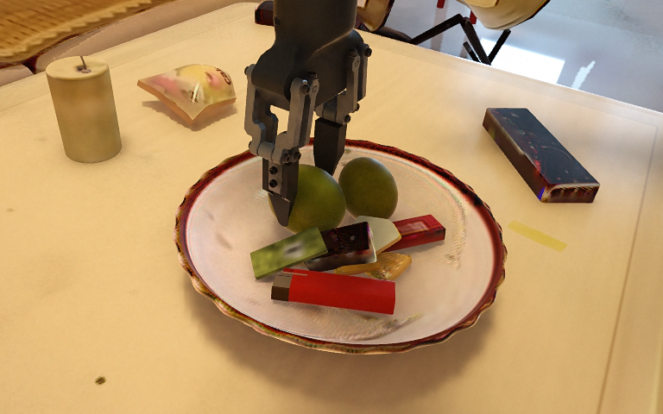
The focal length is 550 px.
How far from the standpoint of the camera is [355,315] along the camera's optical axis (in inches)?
13.98

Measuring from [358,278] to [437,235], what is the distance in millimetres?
79

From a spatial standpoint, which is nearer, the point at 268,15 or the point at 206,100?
the point at 206,100

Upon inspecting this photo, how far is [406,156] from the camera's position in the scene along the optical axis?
468 mm

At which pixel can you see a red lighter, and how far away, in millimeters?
(293,285), 351 millimeters

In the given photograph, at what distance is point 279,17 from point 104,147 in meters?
0.259

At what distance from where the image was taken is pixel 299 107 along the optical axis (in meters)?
0.316

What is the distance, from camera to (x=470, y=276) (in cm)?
37.7

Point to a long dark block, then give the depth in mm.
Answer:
(546, 168), 519 mm

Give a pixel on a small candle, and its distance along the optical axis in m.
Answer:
(91,108), 0.473 m

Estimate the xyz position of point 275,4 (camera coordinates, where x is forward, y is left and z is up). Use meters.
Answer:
(0.318, 0.032, 0.116)

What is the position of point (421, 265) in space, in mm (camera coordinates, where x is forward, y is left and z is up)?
(401, -65, -42)

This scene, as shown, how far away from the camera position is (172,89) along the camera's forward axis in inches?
22.31

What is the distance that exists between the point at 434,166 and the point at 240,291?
0.195 m

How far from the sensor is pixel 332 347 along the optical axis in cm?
29.6

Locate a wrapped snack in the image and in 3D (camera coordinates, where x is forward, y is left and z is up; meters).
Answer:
(194, 91), at (0.559, 0.138, 0.116)

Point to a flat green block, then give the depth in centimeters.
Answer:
(301, 245), 37.7 centimeters

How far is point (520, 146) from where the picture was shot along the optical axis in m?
0.550

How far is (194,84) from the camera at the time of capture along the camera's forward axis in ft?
1.846

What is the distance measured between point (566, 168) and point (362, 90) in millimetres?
246

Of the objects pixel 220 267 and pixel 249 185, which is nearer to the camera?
pixel 220 267

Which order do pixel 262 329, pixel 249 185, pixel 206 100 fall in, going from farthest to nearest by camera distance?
pixel 206 100
pixel 249 185
pixel 262 329
